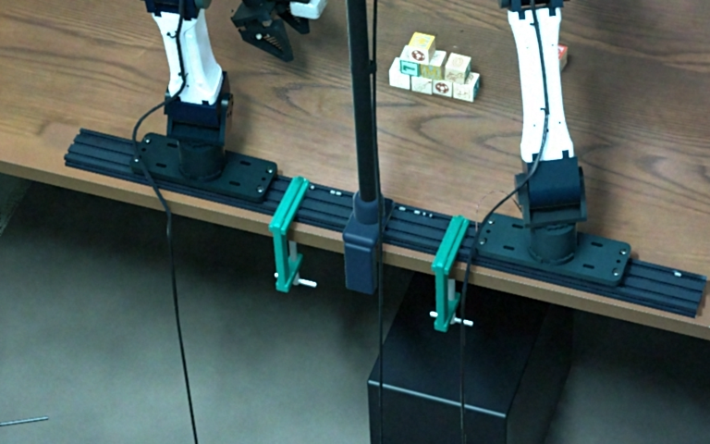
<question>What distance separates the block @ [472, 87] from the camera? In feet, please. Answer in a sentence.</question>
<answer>It's 10.9 ft away.</answer>
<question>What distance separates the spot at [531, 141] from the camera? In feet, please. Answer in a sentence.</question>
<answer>It's 9.8 ft away.</answer>
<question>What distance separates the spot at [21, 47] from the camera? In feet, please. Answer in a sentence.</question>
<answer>It's 11.3 ft away.</answer>
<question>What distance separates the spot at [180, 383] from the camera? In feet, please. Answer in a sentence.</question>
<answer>It's 13.0 ft away.</answer>
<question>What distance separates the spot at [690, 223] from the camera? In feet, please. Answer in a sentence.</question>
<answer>It's 10.4 ft away.</answer>
